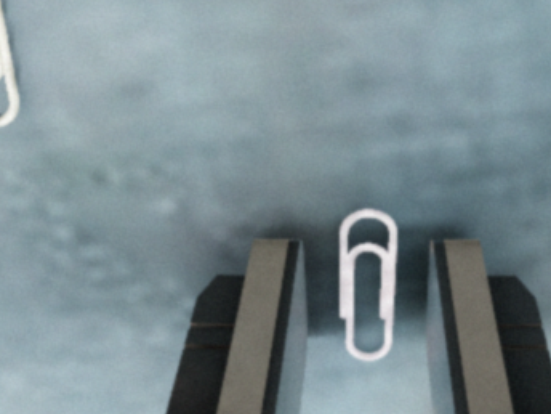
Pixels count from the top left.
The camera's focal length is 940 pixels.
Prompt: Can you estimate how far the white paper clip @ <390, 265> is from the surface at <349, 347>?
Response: 0.017m

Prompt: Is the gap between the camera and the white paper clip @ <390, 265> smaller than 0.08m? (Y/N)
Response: N

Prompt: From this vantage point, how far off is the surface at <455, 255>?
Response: 0.127m

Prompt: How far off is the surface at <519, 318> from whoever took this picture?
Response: 0.121m

